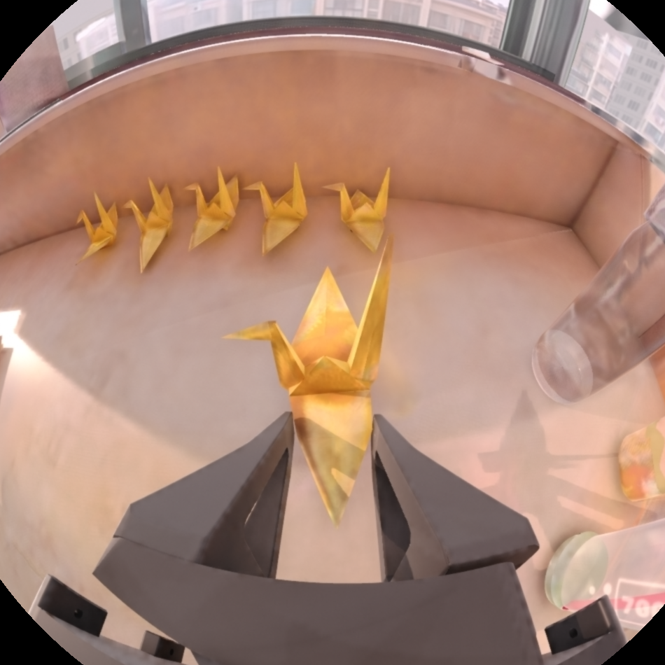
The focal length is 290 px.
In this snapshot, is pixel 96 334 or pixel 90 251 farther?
pixel 90 251

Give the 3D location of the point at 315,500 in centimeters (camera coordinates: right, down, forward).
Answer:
(-1.0, 9.2, 14.2)

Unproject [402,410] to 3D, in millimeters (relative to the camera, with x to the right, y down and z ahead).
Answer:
(43, 48, 172)

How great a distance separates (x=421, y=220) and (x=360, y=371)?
23.1 cm

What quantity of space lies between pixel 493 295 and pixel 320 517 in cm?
21.8

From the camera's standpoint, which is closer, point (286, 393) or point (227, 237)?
point (286, 393)

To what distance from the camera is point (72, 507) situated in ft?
0.387

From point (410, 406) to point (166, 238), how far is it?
274 millimetres

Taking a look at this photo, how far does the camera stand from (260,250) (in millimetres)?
244

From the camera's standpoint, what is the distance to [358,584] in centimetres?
3.1

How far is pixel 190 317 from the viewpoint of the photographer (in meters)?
0.204

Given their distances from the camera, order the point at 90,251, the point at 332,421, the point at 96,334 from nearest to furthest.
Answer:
the point at 332,421, the point at 96,334, the point at 90,251

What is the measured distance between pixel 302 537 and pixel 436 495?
117mm

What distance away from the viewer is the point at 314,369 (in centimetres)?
10.7

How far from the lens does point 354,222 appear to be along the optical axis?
0.249 meters

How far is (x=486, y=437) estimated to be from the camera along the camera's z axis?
161 millimetres

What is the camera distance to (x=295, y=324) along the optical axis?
0.204m
